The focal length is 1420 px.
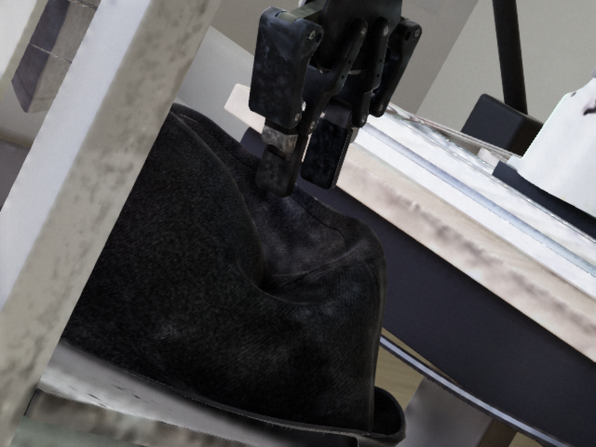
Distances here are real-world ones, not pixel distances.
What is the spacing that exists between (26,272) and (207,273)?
6.60 inches

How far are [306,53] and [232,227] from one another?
99 millimetres

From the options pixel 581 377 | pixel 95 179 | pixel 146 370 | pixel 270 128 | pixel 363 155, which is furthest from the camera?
pixel 363 155

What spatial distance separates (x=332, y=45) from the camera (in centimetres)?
74.6

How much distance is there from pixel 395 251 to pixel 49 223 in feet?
2.354

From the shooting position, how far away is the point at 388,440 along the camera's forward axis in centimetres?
69.6

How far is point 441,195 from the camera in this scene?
123.5 cm

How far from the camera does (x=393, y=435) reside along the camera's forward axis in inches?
27.65

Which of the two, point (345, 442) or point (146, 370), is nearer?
point (146, 370)

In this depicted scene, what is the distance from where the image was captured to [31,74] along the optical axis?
665 mm

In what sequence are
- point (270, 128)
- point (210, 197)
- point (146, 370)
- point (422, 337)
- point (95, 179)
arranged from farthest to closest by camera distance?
point (422, 337), point (270, 128), point (210, 197), point (146, 370), point (95, 179)

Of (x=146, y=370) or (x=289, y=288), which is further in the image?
(x=289, y=288)

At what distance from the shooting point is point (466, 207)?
1220 millimetres

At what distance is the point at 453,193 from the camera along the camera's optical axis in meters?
1.228

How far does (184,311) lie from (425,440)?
62.4 cm

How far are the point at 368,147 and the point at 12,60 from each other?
2.377 feet

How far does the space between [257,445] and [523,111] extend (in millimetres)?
1099

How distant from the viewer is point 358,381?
2.290ft

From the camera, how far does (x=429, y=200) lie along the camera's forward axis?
1.216 m

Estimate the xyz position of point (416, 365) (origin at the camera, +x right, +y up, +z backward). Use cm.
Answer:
(9.5, -11.4, -113.7)

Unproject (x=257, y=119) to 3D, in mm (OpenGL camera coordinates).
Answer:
(-36, 93, -1277)

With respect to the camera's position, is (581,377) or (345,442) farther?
(581,377)

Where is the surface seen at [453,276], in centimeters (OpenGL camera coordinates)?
(12.9, -4.4, -117.5)
